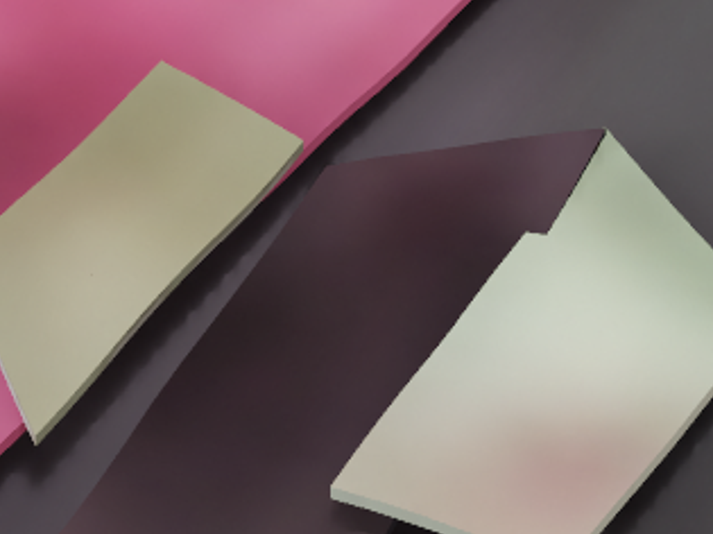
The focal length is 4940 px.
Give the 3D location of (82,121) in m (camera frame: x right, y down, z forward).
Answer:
(-0.030, -0.016, 0.542)

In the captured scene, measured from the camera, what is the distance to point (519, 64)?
1.838 ft

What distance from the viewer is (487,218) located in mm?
533

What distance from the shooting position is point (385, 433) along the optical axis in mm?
502

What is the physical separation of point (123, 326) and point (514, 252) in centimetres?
4.5

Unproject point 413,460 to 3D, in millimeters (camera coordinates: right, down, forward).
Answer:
(6, 20, 499)

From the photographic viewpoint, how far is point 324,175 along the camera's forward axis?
0.54 metres

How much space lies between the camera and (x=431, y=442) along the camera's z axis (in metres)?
0.50

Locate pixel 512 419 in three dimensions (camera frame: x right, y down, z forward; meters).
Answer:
(0.016, 0.016, 0.505)

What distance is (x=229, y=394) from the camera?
511 millimetres

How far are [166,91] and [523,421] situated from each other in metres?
0.06

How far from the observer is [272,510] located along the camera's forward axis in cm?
50.0

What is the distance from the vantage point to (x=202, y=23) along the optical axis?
1.821ft

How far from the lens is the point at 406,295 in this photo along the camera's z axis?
20.61 inches
